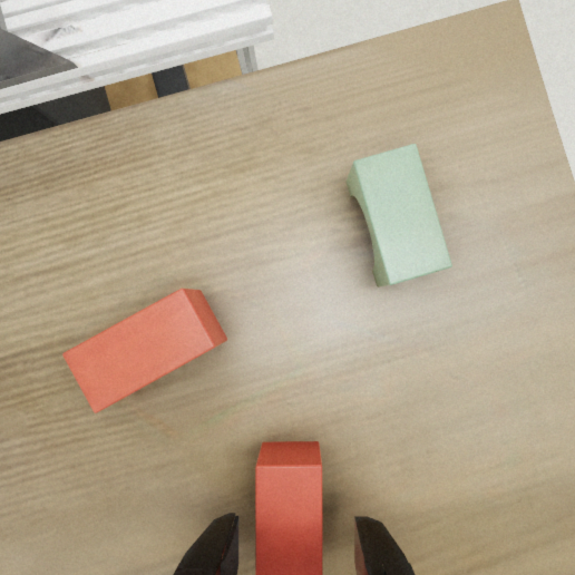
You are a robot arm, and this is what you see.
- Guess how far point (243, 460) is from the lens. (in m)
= 0.200
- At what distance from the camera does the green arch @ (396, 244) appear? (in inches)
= 6.7
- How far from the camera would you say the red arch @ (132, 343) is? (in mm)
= 173
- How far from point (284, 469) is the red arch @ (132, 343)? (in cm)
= 8.8
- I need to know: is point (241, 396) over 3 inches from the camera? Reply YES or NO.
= YES
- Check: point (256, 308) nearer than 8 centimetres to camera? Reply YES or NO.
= NO
